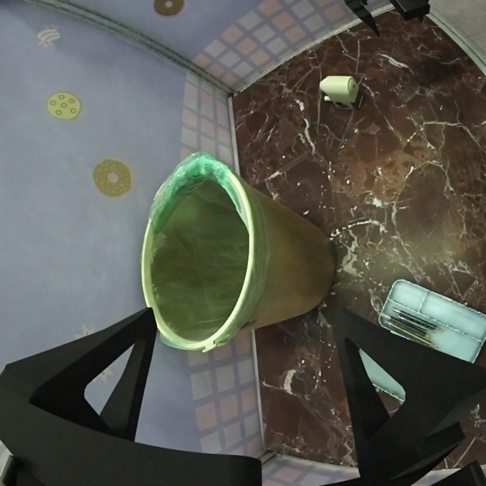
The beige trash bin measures 29 cm across.
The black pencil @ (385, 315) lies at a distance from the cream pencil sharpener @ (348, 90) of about 44 cm.
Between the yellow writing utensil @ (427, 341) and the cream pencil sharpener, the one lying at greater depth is the cream pencil sharpener.
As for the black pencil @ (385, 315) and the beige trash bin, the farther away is the beige trash bin.
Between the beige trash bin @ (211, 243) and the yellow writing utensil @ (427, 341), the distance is 45 cm.
